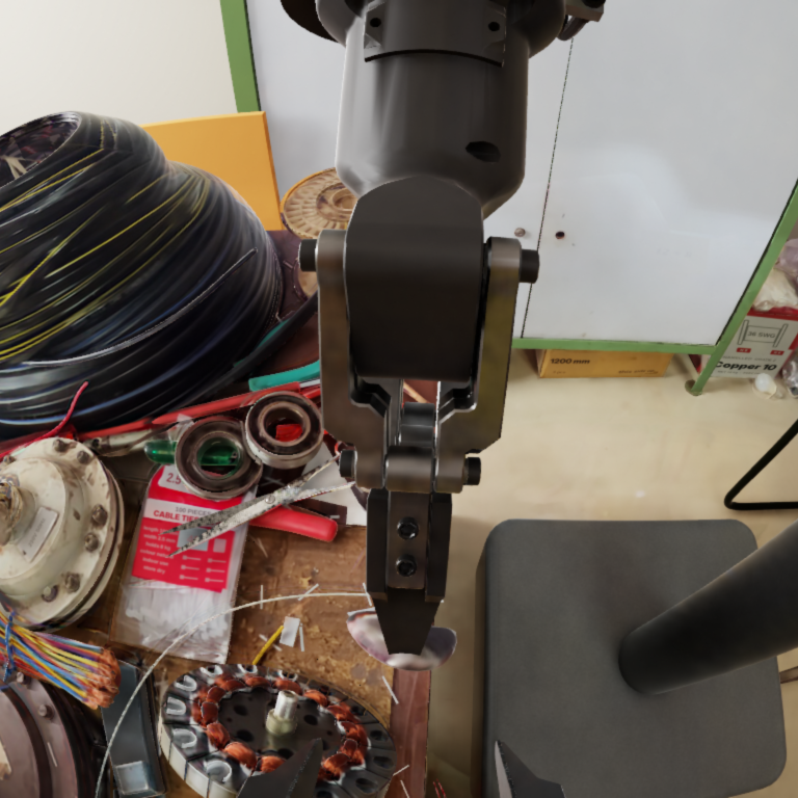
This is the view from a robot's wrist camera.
alignment offset from the tool axis to the dark grey block at (141,746) = 18.3 centimetres to the left, 11.3 centimetres down.
the dark grey block at (141,746) depth = 25.6 centimetres.
fingertips nearer the cream fan motor at (58,521) or the spot at pixel (201,336) = The cream fan motor at (58,521).
